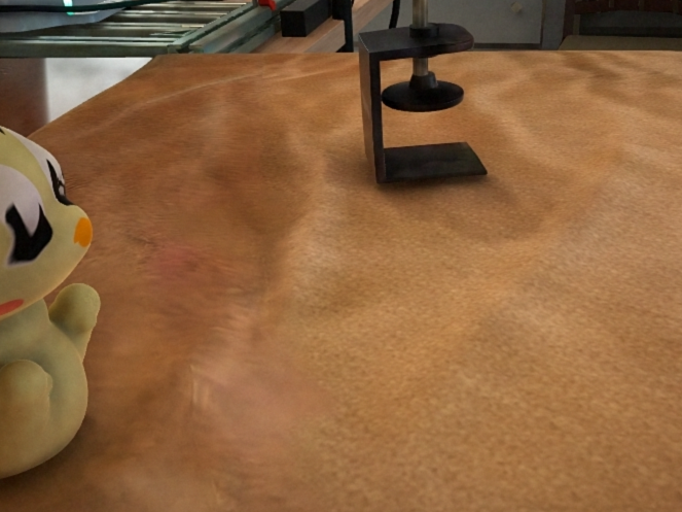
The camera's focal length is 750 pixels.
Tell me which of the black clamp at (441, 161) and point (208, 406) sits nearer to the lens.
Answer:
point (208, 406)
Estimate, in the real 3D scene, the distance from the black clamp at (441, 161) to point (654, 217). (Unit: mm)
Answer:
about 119 mm
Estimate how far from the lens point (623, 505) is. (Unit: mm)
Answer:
about 198 mm
